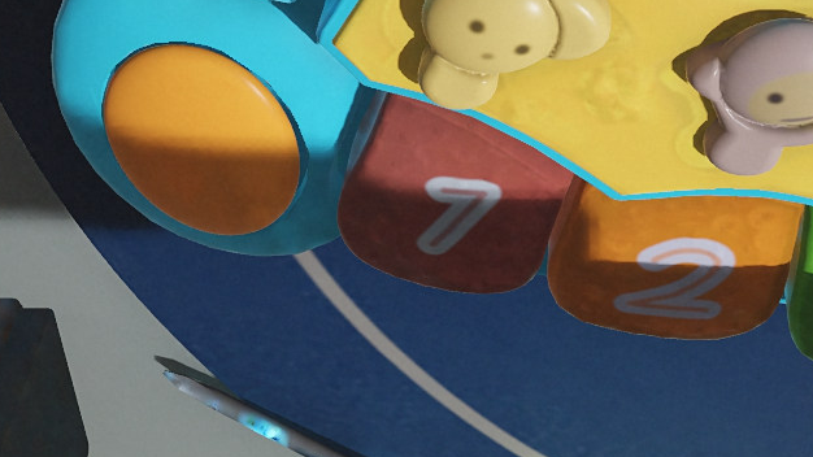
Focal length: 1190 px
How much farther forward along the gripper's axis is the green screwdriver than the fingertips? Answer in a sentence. The along-axis distance from the fingertips to the green screwdriver works out to 1.8 inches.
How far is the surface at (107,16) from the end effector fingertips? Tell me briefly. Distance from the fingertips to the surface at (107,16): 2.0 inches.
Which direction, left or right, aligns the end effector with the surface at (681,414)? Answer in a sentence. For alignment with the surface at (681,414), the direction of travel is right.
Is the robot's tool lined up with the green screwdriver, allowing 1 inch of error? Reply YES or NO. NO.
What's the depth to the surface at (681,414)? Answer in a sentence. Along the camera's viewing axis, the surface at (681,414) is 7.2 inches out.
